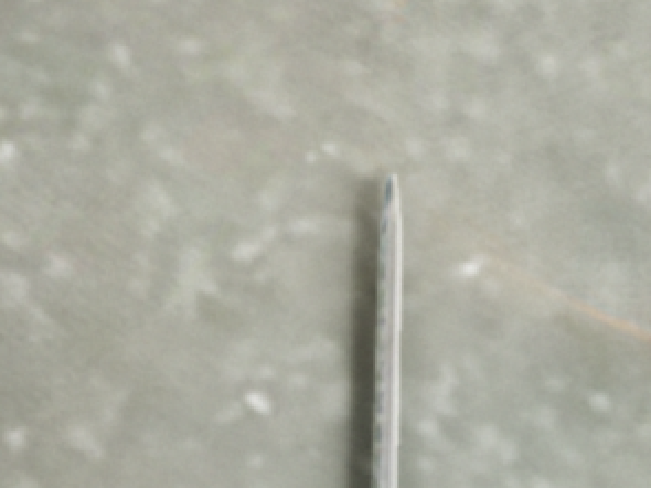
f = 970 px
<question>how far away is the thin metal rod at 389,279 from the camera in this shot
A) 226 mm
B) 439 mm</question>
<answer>A</answer>
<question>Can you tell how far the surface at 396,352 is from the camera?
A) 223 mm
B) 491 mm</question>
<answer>A</answer>
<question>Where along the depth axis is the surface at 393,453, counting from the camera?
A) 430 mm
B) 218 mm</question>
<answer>B</answer>
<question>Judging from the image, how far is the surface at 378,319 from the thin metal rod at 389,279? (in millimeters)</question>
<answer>10 mm</answer>
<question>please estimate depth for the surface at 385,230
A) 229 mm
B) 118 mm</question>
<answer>A</answer>
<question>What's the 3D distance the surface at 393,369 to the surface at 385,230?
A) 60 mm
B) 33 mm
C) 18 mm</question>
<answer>B</answer>
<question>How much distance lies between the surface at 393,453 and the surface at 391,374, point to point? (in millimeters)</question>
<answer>17 mm</answer>
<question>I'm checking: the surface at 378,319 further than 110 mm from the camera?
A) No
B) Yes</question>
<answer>B</answer>
